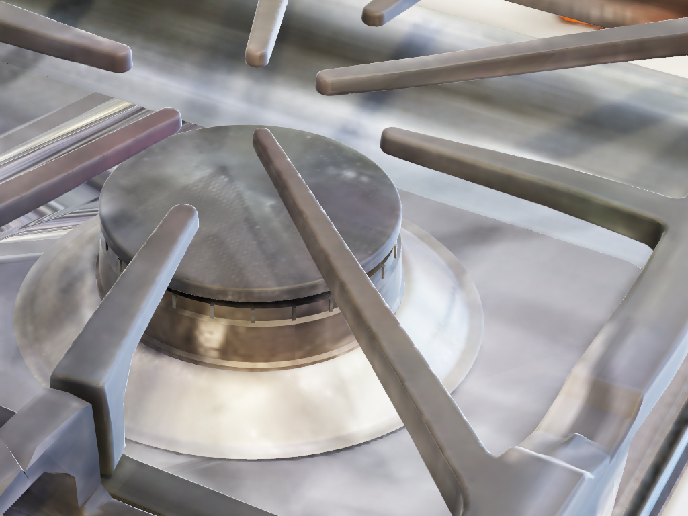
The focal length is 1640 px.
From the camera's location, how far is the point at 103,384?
35.6 cm

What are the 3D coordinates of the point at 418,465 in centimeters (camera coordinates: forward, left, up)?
(45.2, -2.1, -5.7)

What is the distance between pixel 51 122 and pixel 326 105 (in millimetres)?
99

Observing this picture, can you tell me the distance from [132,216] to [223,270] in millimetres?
38

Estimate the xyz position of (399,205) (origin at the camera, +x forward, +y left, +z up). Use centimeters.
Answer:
(48.5, -1.6, 1.5)

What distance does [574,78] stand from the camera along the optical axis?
56.4 cm

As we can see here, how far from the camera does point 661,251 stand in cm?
40.8

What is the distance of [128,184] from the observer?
48.8 centimetres

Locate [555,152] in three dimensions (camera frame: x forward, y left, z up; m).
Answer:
(0.567, -0.073, 0.036)

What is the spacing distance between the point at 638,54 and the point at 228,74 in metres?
0.17

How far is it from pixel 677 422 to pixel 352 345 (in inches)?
4.11

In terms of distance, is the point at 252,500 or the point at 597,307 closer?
the point at 252,500

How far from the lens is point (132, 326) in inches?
14.65

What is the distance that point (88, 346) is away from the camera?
1.198 feet

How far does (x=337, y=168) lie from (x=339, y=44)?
0.354 feet

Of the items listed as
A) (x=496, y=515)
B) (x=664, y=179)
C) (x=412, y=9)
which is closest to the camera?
(x=496, y=515)

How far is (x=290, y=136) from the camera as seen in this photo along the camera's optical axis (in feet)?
1.69

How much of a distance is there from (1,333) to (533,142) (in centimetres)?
19.6

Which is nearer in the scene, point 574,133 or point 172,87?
point 574,133

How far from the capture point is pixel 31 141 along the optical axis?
0.58m

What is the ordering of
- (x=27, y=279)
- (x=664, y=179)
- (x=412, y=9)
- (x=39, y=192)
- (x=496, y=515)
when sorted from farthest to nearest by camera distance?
(x=412, y=9) > (x=664, y=179) > (x=27, y=279) > (x=39, y=192) > (x=496, y=515)

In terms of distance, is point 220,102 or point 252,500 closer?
point 252,500

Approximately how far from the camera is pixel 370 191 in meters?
0.49
